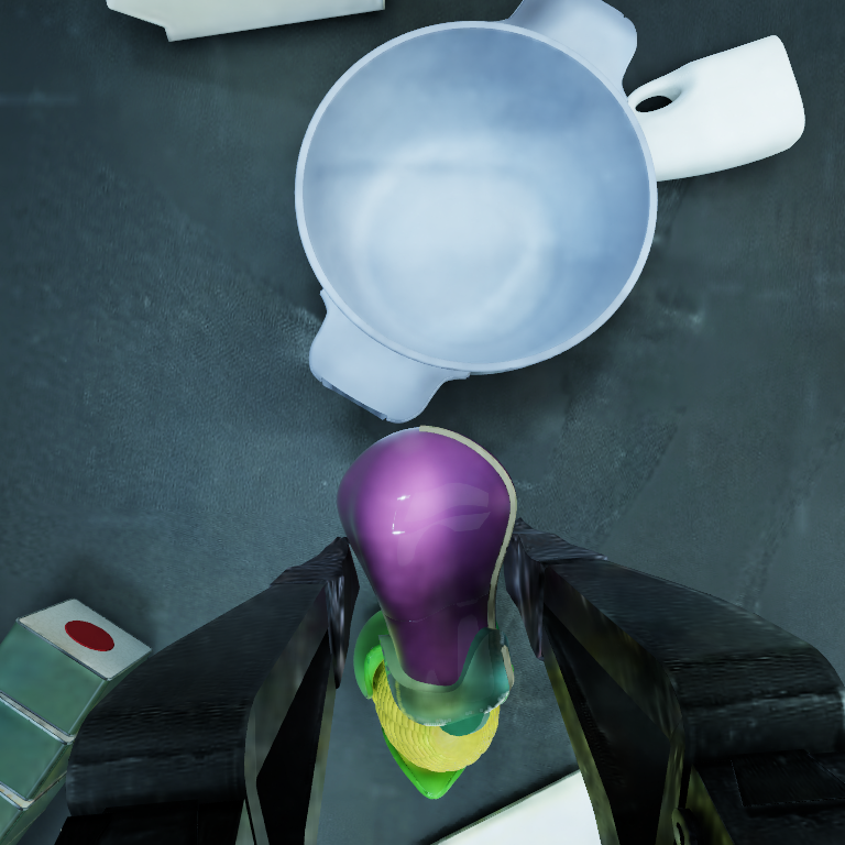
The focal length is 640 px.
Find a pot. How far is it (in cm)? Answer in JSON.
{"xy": [491, 171], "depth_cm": 26.0}
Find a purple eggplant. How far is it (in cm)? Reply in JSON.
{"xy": [440, 512], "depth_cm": 12.9}
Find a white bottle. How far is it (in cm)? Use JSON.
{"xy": [738, 121], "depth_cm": 24.2}
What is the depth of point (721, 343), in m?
0.263
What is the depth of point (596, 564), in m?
0.119
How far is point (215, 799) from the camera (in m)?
0.072
